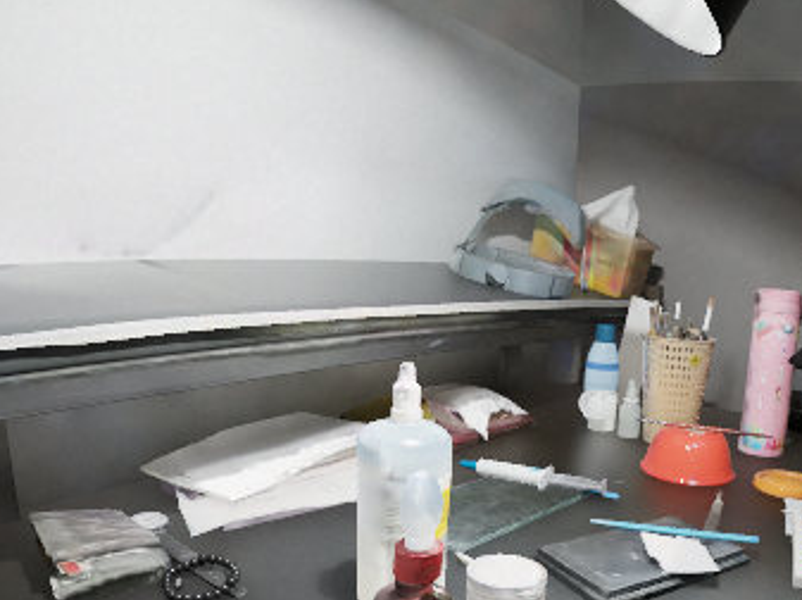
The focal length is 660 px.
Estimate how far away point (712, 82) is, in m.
1.134
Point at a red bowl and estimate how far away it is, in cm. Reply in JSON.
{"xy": [667, 458], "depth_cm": 71.7}
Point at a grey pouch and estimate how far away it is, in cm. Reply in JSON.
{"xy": [98, 563], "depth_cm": 38.9}
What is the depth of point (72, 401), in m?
0.354
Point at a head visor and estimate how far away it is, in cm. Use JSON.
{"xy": [553, 286], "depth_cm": 83.7}
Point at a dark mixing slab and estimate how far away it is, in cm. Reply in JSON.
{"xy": [631, 570], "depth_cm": 46.2}
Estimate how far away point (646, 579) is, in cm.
44.7
